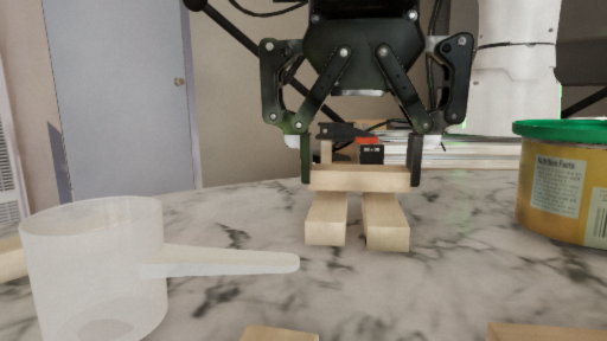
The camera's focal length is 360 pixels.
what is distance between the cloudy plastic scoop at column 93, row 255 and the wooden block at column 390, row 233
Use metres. About 0.150 meters.
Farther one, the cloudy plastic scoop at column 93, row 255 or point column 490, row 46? The farther one is point column 490, row 46.
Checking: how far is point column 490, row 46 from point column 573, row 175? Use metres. It's about 0.427 meters.
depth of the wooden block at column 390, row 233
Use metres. The camera is 0.207 meters from the wooden block at column 390, row 233.
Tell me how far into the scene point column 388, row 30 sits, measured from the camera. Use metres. Depth: 0.231 meters.
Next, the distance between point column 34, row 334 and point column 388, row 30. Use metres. I get 0.243 meters.
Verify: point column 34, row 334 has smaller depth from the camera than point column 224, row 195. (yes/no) yes
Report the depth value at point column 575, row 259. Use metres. Around 0.197 meters.
